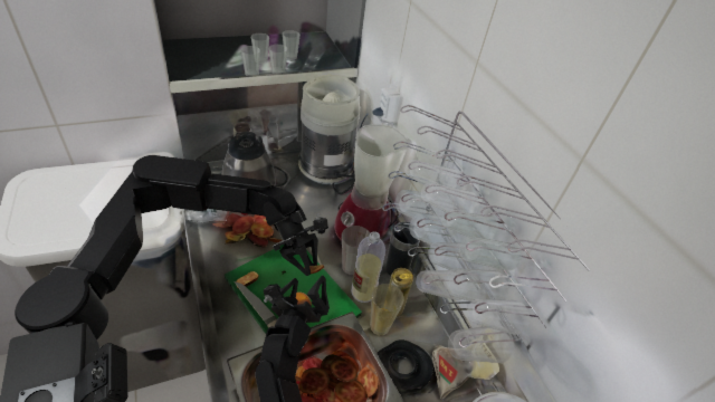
Q1. what depth is the point at [50, 377] at
(A) 2379mm
(B) 4336mm
(C) 1305mm
(D) 716mm
A1. (D)

Q2. Taking depth into account, what's the distance between the translucent cup seen at [389, 299] and the citrus juicer seen at [311, 115]?
(A) 215mm
(B) 645mm
(C) 373mm
(D) 1117mm
A2. (B)

Q3. Compute the depth of the citrus juicer seen at [311, 115] in camera coordinates.
(A) 1472mm
(B) 710mm
A3. (A)

Q4. How much farther than the point at [137, 185] is the translucent cup seen at [389, 299] from the camera?
(A) 169mm
(B) 763mm
(C) 80mm
(D) 359mm
A4. (A)

